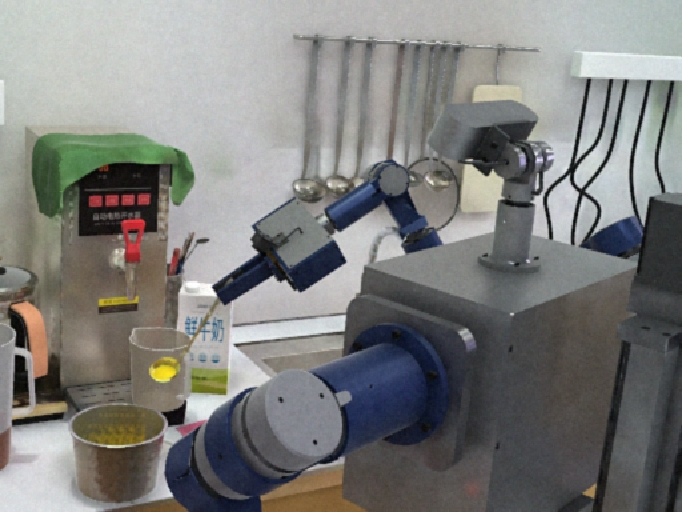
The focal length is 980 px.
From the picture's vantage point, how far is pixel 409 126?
2.19m

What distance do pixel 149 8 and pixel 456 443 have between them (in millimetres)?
1220

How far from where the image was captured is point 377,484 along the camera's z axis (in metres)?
1.03

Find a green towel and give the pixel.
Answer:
(53, 155)

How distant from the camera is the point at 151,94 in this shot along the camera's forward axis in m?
1.88

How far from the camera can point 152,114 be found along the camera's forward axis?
189.6 centimetres

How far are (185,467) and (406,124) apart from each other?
4.897 feet

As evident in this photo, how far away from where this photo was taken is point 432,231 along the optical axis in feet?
5.00

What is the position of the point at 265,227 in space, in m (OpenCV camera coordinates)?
(-0.115, -0.044, 1.495)

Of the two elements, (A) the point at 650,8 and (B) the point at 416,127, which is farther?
(A) the point at 650,8

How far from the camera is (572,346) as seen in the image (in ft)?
3.29

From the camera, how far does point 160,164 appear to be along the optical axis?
1632 mm

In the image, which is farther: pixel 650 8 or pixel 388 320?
pixel 650 8

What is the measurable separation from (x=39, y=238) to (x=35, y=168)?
142 mm

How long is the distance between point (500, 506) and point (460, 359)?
17.9cm

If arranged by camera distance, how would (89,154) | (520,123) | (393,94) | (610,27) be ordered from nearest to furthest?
(520,123) → (89,154) → (393,94) → (610,27)

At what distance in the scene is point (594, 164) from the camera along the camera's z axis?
2521 mm

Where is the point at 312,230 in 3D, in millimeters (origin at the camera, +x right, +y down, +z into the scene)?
(-42, -38, 1444)
